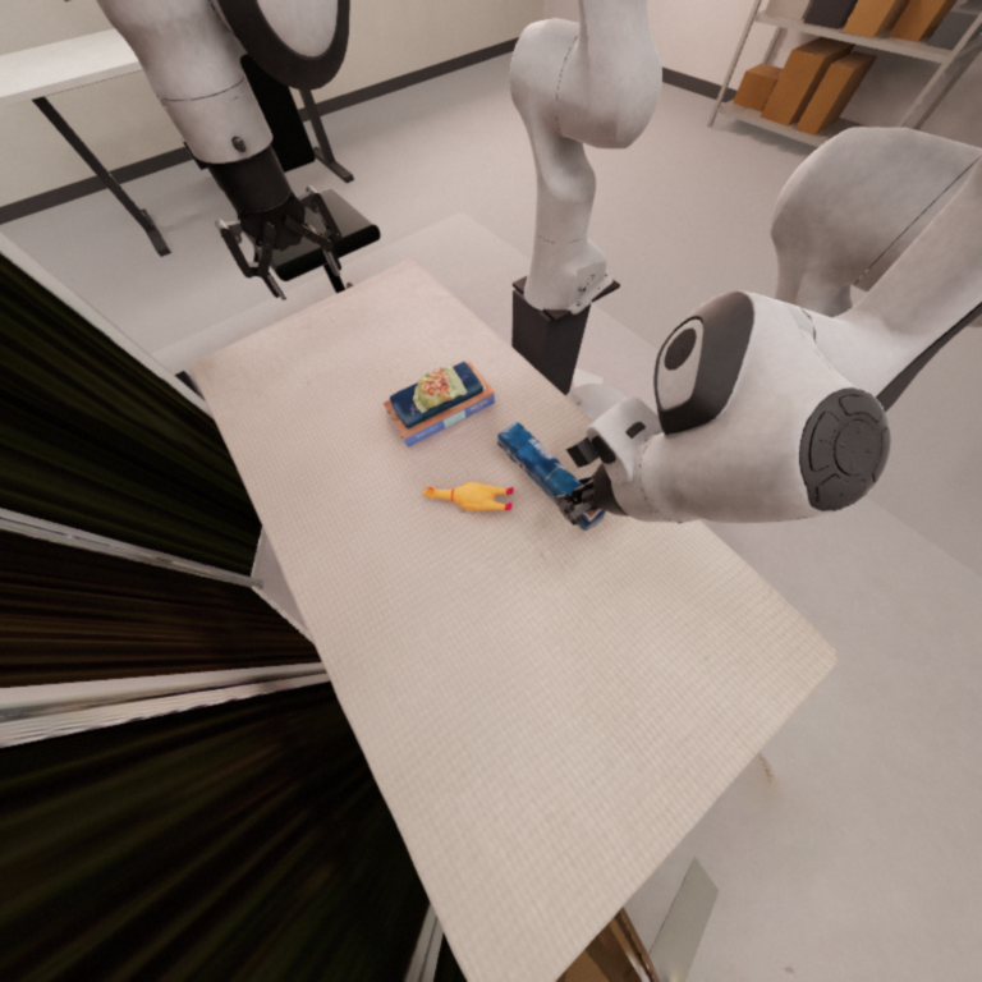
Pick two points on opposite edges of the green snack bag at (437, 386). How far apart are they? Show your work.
True size ~ 9.5 cm
Opposite edges: (413, 397), (458, 377)
Size in the image = sqrt((458 - 413)**2 + (397 - 377)**2) = 49 px
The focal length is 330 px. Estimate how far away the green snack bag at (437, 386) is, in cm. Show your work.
Depth = focal length * true size / size in the image = 330 * 9.5 / 49 = 64.0 cm
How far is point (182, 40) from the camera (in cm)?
29.1
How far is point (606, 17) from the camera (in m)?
0.419
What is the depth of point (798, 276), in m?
0.380
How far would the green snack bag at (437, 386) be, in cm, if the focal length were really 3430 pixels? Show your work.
Depth = focal length * true size / size in the image = 3430 * 9.5 / 49 = 665.0 cm
